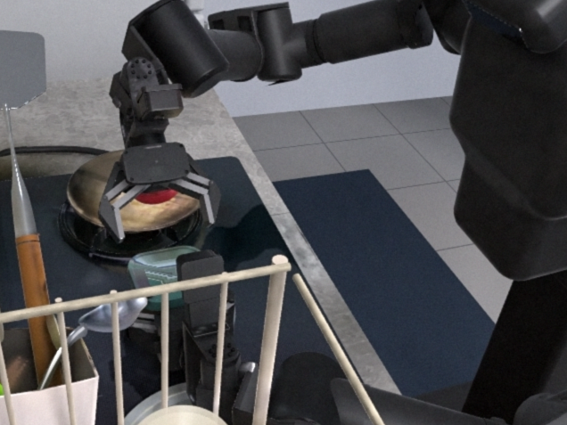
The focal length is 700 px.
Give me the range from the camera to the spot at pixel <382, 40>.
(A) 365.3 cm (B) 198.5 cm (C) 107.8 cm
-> C
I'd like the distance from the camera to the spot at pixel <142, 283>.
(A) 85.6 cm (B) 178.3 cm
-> A
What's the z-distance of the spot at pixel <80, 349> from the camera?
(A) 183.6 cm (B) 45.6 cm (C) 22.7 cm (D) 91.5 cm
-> B
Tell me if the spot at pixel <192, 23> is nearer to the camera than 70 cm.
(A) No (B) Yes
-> A
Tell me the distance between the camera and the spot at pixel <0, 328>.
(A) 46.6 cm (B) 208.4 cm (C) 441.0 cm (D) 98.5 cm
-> A
